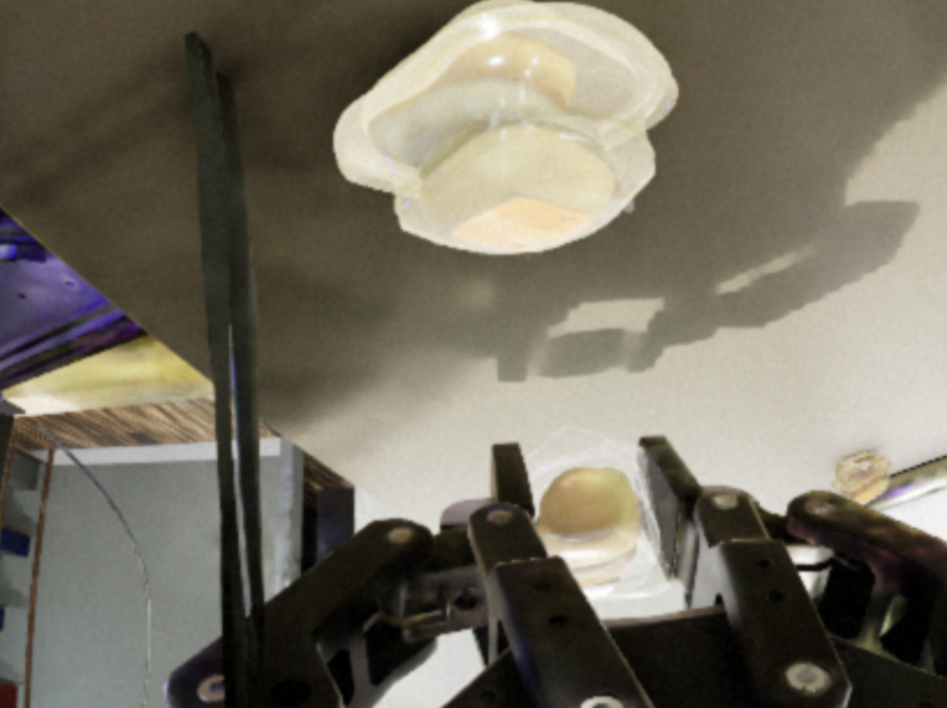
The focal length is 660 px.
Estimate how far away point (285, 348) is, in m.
0.171
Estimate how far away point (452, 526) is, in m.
0.127
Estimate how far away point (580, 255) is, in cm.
13.9
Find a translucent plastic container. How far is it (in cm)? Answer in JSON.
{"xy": [475, 142], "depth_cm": 7.0}
